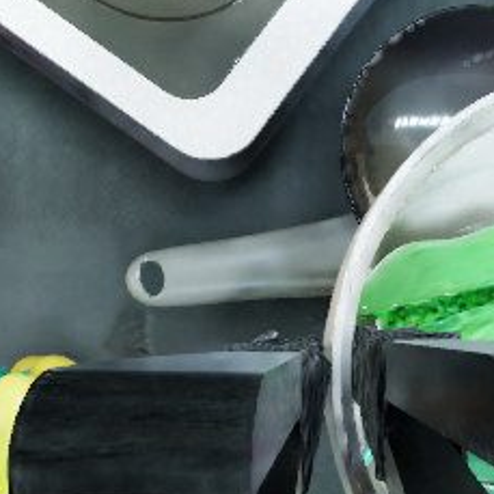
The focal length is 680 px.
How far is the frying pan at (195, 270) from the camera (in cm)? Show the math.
True span ~ 2.2 cm
Edge pixels: (239, 237), (251, 299)
Span in pixels = sqrt((251 - 239)**2 + (299 - 237)**2) = 63 px
Distance from the camera = focal length * true span / span in pixels = 680 * 2.2 / 63 = 23.7 cm
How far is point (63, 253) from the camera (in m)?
0.258
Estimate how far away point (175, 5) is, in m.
0.243
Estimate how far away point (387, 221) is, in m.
0.128
